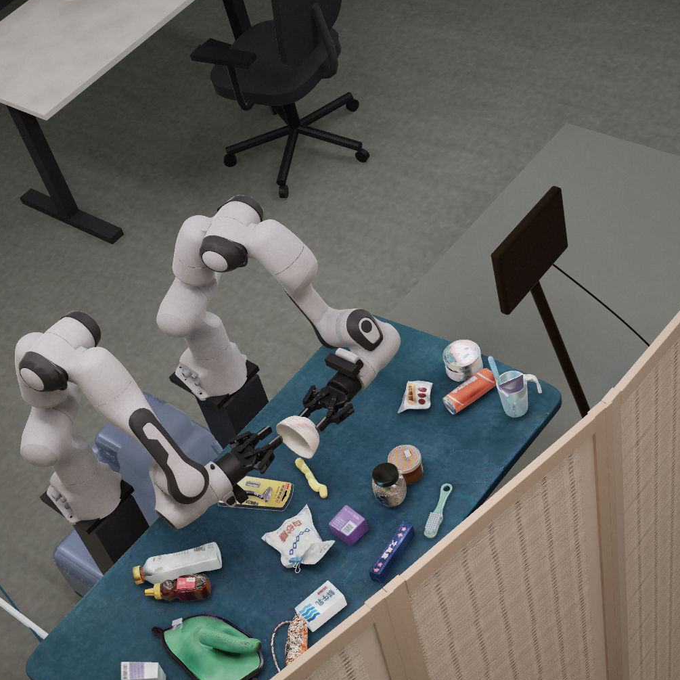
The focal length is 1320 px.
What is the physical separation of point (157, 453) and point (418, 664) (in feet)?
3.399

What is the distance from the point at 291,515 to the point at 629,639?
959 millimetres

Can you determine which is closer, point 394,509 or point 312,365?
point 394,509

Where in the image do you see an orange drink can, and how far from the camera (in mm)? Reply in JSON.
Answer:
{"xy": [473, 386], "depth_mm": 3482}

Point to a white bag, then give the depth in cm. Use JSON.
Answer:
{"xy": [307, 539], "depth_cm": 324.6}

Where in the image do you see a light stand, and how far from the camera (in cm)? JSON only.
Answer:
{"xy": [526, 250], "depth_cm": 252.6}

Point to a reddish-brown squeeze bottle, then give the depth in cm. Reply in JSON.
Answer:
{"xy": [169, 591], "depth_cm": 325.1}

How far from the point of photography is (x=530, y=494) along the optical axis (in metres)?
2.142

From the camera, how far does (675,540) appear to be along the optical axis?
2.772m

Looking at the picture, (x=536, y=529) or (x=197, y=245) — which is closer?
(x=536, y=529)

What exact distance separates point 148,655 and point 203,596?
0.191 m

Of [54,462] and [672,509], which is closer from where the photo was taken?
[672,509]

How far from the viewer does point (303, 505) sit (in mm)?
3400

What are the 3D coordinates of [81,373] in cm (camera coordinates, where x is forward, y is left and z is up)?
(297.1, 58.1, -7.4)

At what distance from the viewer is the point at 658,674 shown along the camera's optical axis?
3.105 meters

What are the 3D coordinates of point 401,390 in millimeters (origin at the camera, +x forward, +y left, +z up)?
(3598, -168, -136)

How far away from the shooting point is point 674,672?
3213 millimetres

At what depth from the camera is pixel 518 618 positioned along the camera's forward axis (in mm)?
2355

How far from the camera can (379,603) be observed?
6.519ft

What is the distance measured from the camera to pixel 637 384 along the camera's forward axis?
219.9 centimetres

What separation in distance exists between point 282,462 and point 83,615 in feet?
2.107
